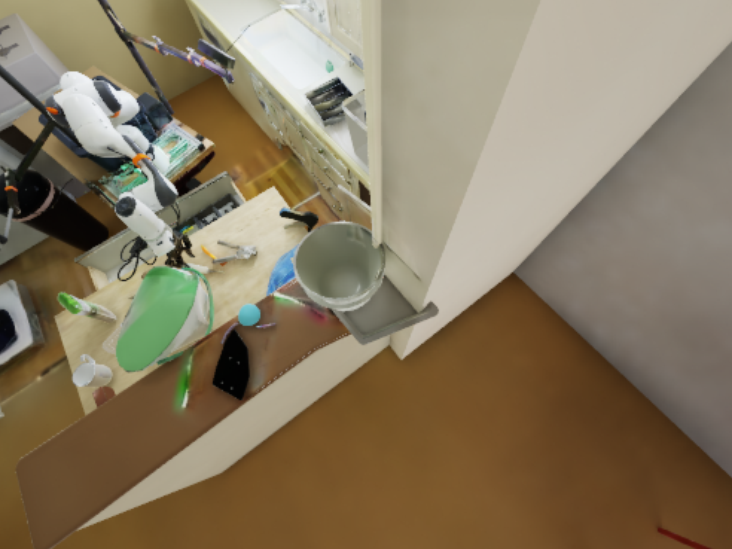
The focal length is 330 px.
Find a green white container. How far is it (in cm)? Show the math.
Position in the image: (162, 317)
Edges: (165, 266), (165, 361)
Size in the image = 361 - 266 = 95 px
Real size ≈ 31.8 cm
Depth = focal length × real size / size in the image = 330 × 31.8 / 95 = 110.5 cm
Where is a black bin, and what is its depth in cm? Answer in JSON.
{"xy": [75, 229], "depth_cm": 231.1}
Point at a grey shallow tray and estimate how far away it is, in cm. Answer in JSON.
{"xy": [378, 313], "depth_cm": 107.1}
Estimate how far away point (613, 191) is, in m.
1.293
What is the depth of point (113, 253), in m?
1.575
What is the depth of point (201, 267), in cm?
136.0
